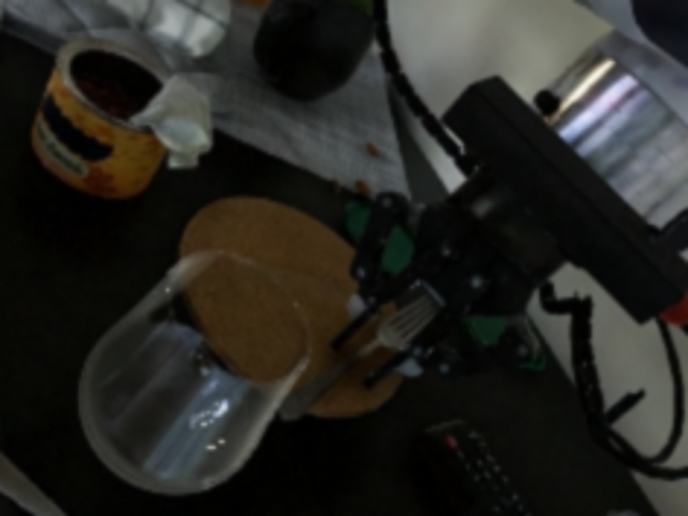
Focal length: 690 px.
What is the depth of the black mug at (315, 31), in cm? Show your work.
Physical span ≈ 10.2 cm
Edges: (269, 0), (364, 63)
Apparent span = √((364 − 269)² + (63 − 0)²) = 114 px
Depth = focal length × physical span / apparent span = 690 × 10.2 / 114 = 61.7 cm
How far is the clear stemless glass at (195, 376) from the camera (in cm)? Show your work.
Physical span ≈ 11.2 cm
Edges: (106, 466), (285, 287)
Apparent span = √((285 − 106)² + (466 − 287)²) = 253 px
Depth = focal length × physical span / apparent span = 690 × 11.2 / 253 = 30.5 cm
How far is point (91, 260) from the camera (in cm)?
41.4
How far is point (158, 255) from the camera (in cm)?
44.7
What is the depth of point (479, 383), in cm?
54.6
